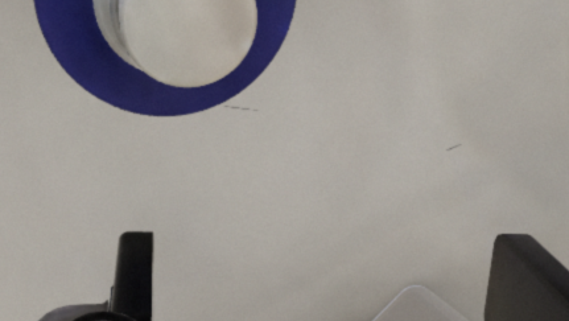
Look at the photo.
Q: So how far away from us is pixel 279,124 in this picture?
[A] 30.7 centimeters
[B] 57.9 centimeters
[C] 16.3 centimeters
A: A
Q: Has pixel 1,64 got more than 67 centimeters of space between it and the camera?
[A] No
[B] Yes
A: A
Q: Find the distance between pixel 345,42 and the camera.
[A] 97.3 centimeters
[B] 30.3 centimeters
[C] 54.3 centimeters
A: B
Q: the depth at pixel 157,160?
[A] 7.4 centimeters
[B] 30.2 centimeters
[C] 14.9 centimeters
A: B
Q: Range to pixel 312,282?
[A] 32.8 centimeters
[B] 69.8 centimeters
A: A
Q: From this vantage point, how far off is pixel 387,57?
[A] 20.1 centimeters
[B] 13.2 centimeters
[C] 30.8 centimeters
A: C
